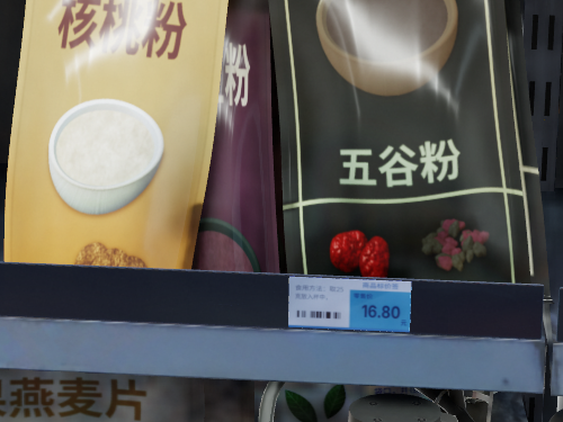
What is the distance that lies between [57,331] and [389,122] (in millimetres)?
240

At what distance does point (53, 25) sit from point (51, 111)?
54mm

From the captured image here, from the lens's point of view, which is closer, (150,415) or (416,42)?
(416,42)

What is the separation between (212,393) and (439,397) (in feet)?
0.66

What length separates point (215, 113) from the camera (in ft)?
4.56

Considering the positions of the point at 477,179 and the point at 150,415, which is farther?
the point at 150,415

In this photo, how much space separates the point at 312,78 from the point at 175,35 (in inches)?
3.47

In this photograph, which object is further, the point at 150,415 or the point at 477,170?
the point at 150,415

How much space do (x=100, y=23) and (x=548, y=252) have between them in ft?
1.19

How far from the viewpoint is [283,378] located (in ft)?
4.48

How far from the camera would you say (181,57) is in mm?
1379

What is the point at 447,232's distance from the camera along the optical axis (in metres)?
1.35

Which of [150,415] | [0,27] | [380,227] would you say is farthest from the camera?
[0,27]

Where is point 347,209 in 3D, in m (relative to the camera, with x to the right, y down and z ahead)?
(0.040, -0.001, 1.360)

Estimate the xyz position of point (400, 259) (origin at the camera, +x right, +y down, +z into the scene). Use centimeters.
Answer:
(7.2, 2.9, 135.9)

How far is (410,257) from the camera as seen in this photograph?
135.8 centimetres

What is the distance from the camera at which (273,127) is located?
4.807 ft

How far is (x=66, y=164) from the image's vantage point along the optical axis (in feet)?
4.49

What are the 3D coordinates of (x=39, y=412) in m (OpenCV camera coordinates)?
(-0.160, 0.134, 1.489)

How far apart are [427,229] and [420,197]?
1.9 centimetres

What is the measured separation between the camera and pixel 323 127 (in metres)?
1.37

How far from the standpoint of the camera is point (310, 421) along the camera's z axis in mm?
1583

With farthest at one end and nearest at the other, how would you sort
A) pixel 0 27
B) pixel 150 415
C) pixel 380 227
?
pixel 0 27 → pixel 150 415 → pixel 380 227
